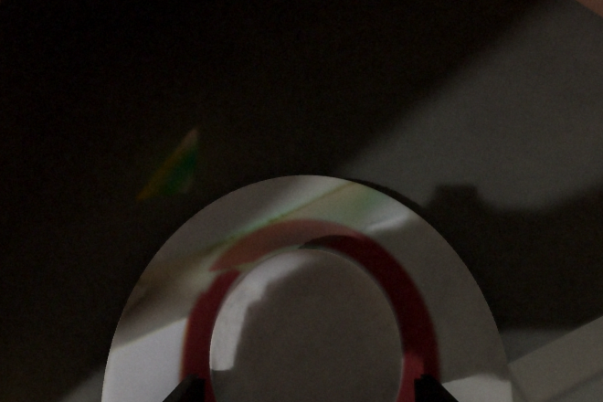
Question: aim check on the surface at [401, 290], tolerance 0.025m
A) No
B) Yes
Answer: A

Question: Can you see if the surface at [495, 400] is left of the fingertips?
A) No
B) Yes
Answer: A

Question: How far ahead of the fingertips is the surface at [401, 290], measured along the gripper's pointing direction?
A) 0.03m
B) 0.02m
Answer: A

